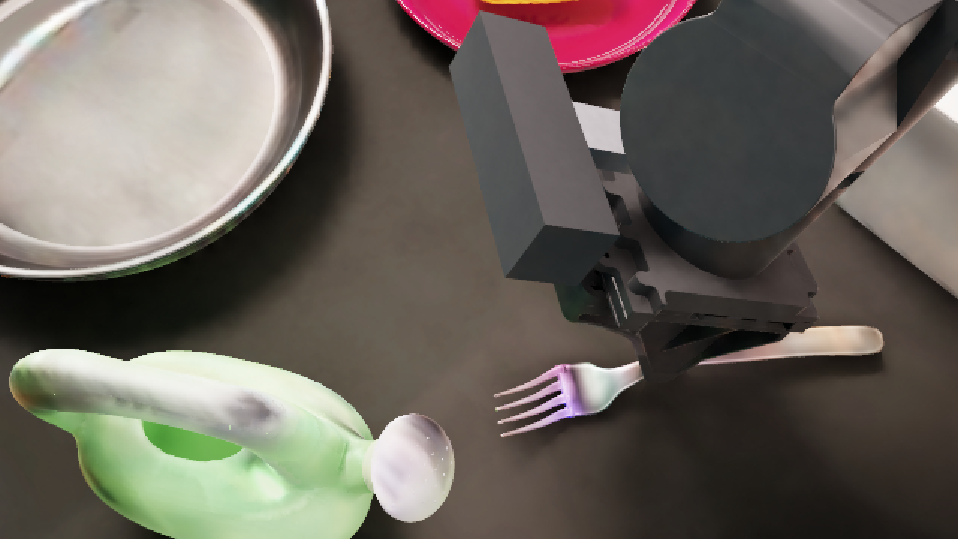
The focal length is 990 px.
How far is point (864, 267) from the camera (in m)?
0.489
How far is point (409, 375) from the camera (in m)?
0.461
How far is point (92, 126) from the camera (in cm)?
50.7
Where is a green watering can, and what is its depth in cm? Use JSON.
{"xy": [178, 412], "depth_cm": 32.8}
